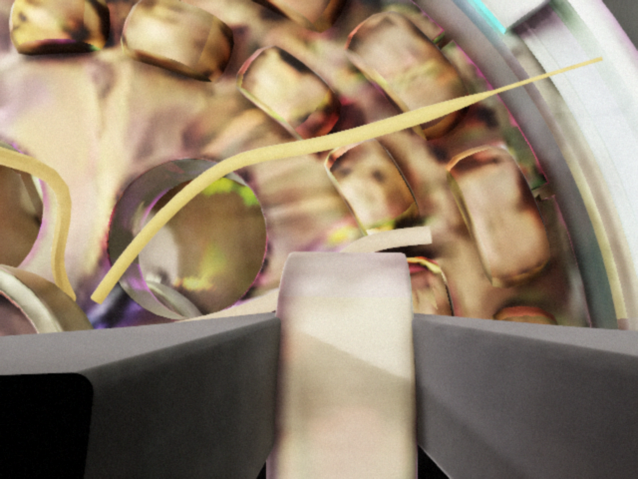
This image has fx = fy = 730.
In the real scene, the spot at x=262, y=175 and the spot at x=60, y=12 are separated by 4.2 cm, point to point.
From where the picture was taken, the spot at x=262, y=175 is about 11.6 cm away.
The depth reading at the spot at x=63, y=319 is 8.9 cm.
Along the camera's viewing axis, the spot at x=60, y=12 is 11.7 cm out.
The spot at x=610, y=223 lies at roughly 9.7 cm from the camera.
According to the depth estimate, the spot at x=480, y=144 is 11.3 cm from the camera.
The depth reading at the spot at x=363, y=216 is 10.9 cm.
